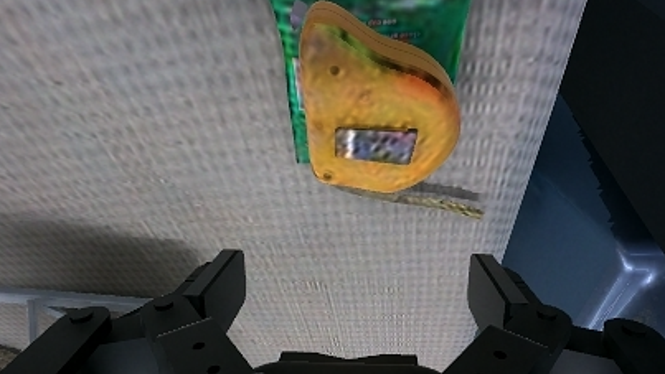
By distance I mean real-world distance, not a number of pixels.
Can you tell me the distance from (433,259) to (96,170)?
0.768 ft

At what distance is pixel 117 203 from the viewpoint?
271mm

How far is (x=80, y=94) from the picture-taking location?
211 mm

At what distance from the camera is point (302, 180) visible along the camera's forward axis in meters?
0.243

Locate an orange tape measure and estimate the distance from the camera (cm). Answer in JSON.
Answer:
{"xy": [398, 98], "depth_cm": 15.3}

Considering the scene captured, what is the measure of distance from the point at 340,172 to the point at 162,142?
113 mm

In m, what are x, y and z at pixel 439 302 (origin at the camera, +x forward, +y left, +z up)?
(0.333, -0.092, -0.099)

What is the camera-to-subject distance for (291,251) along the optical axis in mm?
296

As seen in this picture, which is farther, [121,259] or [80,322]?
[121,259]

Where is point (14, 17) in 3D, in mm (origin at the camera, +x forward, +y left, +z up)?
(184, 144, 77)

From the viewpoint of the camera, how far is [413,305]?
34.0 centimetres

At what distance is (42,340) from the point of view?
0.311 feet

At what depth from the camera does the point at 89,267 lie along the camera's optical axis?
331mm

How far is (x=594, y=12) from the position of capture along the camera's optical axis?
0.421 m

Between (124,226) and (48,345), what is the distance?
0.213 meters

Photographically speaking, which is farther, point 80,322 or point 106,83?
point 106,83

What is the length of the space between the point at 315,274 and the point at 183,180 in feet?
0.416

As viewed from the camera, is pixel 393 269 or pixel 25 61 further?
pixel 393 269
